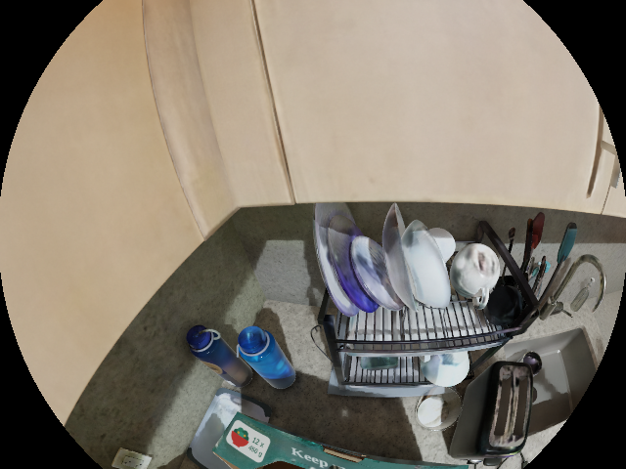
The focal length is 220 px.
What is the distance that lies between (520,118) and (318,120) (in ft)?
0.619

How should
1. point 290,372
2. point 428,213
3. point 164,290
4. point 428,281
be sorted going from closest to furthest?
1. point 428,281
2. point 164,290
3. point 428,213
4. point 290,372

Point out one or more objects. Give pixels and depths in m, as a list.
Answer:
- round mug [465,275]: 0.351 m
- shallow bowl [400,266]: 0.306 m
- dish rack [334,330]: 0.320 m
- dark blue water bottle [211,341]: 0.450 m

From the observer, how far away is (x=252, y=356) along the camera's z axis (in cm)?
42.0

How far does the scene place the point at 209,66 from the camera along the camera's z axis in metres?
0.156

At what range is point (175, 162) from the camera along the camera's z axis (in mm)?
157

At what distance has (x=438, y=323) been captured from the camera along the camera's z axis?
14.93 inches

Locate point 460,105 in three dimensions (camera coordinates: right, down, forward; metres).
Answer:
(0.120, -0.106, 0.126)

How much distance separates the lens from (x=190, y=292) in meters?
0.500

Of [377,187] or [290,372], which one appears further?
[290,372]

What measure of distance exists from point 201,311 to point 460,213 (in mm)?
743

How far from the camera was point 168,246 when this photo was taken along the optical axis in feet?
0.503

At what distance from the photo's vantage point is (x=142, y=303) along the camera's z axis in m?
0.124

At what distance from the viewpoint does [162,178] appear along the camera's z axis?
0.472ft

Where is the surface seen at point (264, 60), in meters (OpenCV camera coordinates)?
(-0.044, -0.158, 0.149)

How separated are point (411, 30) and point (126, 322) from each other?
30.8cm

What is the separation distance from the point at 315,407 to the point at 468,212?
67.7cm

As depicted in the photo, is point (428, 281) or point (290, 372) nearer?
point (428, 281)
